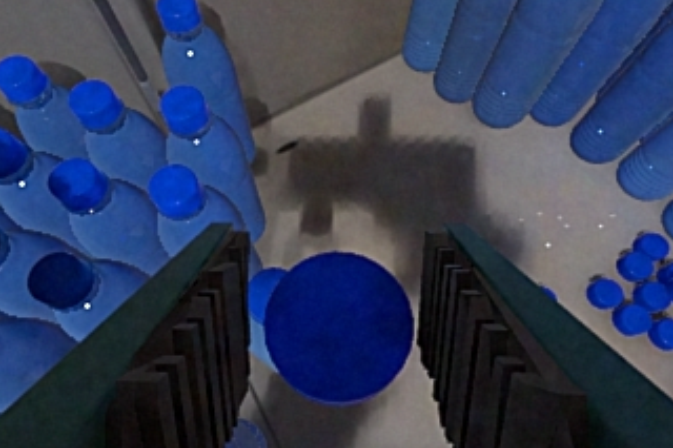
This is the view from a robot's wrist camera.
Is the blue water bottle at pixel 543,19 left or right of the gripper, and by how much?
right: 159 millimeters

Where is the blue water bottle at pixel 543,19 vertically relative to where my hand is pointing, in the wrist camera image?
up: 83 millimeters

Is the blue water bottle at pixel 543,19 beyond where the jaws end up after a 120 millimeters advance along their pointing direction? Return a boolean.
true

